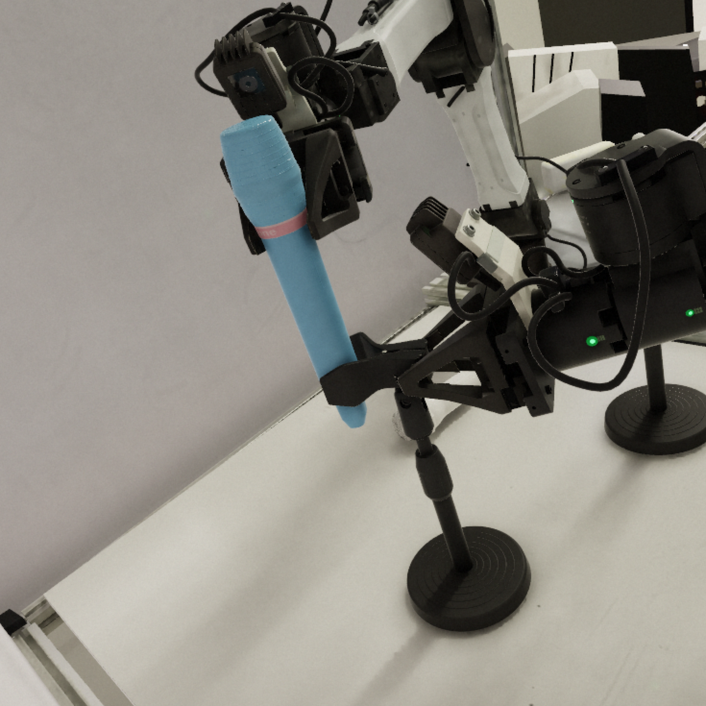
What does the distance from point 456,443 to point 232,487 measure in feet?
0.92

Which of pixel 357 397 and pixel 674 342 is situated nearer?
pixel 357 397

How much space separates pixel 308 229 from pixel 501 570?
1.128 feet

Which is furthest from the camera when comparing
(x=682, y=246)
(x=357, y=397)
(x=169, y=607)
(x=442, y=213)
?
(x=169, y=607)

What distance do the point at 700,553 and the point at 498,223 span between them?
546 mm

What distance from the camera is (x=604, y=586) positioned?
1.930 feet

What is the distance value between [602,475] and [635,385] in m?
0.16

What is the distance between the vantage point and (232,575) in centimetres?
73.4

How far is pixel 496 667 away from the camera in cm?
55.2

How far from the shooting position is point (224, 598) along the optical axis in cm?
70.8

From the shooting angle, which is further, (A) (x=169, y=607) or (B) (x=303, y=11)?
(A) (x=169, y=607)

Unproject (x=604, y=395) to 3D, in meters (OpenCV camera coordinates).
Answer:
(0.291, 0.049, 0.818)

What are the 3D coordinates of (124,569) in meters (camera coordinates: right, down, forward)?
(-0.257, 0.243, 0.796)

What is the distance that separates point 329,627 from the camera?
0.64 m

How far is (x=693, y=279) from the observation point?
16.12 inches

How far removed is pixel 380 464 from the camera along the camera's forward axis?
2.715 ft

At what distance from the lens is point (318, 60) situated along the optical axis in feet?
1.59
